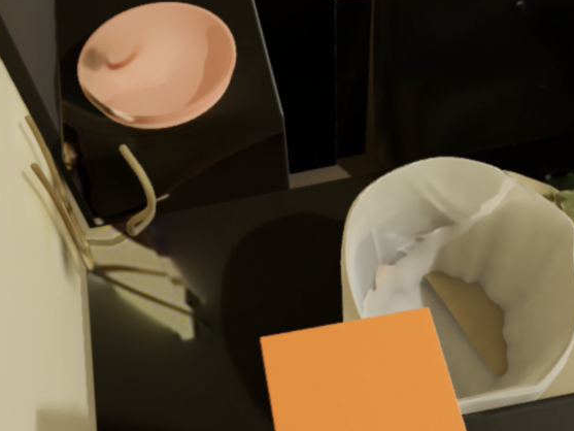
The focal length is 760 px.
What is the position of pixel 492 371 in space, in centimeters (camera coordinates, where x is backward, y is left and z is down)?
(-68.0, -18.2, 13.9)

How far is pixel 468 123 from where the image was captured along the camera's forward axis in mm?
1327

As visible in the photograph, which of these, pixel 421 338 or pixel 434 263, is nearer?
pixel 421 338

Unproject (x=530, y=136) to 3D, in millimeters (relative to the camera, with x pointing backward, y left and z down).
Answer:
(-1362, -430, -139)

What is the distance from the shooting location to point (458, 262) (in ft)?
2.33

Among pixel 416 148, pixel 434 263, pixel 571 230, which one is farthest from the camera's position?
pixel 416 148

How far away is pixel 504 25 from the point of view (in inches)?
48.21

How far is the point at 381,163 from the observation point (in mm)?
1542

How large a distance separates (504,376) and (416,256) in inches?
5.18

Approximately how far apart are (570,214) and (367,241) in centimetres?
22.1

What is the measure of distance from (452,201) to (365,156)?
0.93 meters

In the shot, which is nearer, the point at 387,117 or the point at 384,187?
the point at 384,187

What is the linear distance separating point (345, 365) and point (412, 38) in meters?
0.93

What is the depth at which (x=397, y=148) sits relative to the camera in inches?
53.41

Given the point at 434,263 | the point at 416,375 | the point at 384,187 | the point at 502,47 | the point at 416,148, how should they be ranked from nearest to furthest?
the point at 416,375 < the point at 384,187 < the point at 434,263 < the point at 502,47 < the point at 416,148

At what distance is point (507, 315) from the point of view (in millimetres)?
692

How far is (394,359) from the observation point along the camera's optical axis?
0.37 metres

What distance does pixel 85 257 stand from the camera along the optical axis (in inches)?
29.52

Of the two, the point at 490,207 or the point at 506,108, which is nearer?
the point at 490,207

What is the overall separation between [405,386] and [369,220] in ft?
0.97

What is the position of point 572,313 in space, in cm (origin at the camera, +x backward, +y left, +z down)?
(-56.2, -20.9, 7.2)

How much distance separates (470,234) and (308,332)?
33.9 centimetres

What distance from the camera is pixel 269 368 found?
1.213 ft
